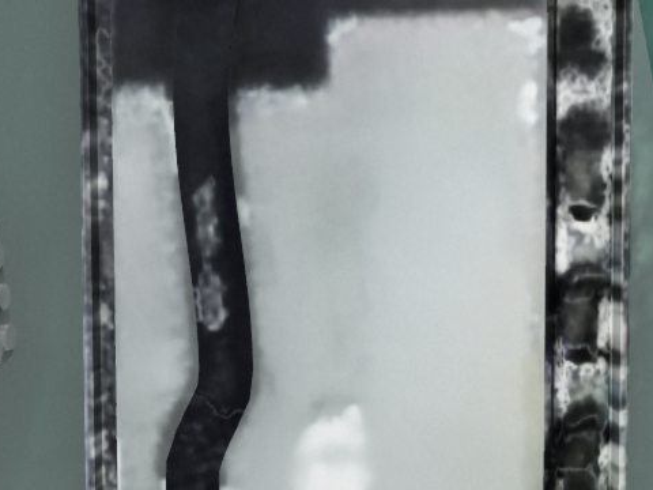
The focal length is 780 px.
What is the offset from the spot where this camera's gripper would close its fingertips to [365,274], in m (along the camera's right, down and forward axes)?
(0.003, 0.005, 0.003)

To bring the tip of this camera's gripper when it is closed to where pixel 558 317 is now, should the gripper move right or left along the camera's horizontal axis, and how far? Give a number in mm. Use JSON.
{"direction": "right", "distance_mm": 30}

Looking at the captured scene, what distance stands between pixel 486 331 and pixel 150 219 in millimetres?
48

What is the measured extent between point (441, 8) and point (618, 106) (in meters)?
0.028

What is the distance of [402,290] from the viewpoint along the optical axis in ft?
0.348

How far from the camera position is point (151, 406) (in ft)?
0.354

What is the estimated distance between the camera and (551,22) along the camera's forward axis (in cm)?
10.7

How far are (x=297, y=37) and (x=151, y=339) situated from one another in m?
0.046

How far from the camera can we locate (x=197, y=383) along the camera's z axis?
106mm

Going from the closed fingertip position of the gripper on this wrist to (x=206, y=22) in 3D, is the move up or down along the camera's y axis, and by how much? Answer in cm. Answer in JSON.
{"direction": "up", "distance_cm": 2.9}

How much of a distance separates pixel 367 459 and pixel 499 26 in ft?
0.203

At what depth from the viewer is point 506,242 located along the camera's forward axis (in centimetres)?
10.5

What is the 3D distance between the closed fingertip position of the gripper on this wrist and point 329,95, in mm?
19

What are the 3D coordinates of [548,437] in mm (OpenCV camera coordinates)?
(32, 27, 109)

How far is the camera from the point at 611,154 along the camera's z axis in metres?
0.107

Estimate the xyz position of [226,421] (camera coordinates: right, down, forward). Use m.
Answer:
(-0.014, 0.024, 0.106)

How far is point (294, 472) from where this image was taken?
108mm

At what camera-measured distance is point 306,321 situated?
0.350 feet

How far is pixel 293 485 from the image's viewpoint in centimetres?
10.8

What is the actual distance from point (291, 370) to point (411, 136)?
0.036 metres

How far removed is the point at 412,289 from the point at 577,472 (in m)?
0.035

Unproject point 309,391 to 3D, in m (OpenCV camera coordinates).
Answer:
(-0.002, 0.020, 0.107)
